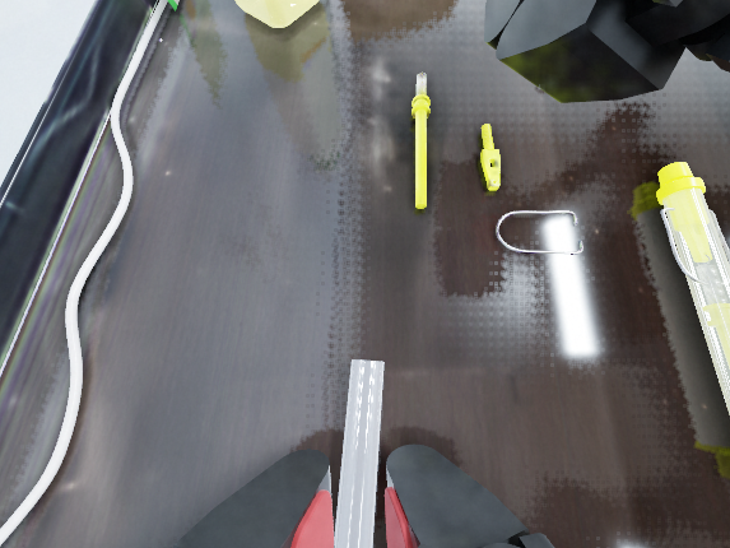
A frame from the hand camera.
<question>Can you tell how far the spot at pixel (x=531, y=348) is from the camera?</question>
<answer>Roughly 17.0 centimetres from the viewpoint.</answer>
<question>Camera distance of the spot at pixel (x=491, y=534)?</question>
<answer>Maybe 9.0 centimetres.</answer>
<question>The white cord near (x=87, y=265) or the clear yellow tube near (x=716, y=282): which one is farther away from the camera?</question>
<answer>The white cord lies farther out.</answer>
